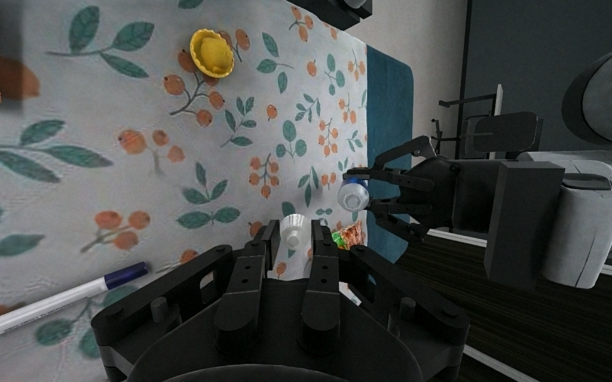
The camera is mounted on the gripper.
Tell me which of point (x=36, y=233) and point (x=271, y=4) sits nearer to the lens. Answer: point (x=36, y=233)
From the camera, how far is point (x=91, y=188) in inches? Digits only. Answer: 7.5
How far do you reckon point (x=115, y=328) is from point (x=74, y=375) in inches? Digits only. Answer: 9.4
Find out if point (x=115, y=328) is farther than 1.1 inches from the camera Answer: Yes.
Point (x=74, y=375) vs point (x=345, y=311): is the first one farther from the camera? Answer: Yes.
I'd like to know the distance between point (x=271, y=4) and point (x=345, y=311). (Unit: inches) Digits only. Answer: 15.6
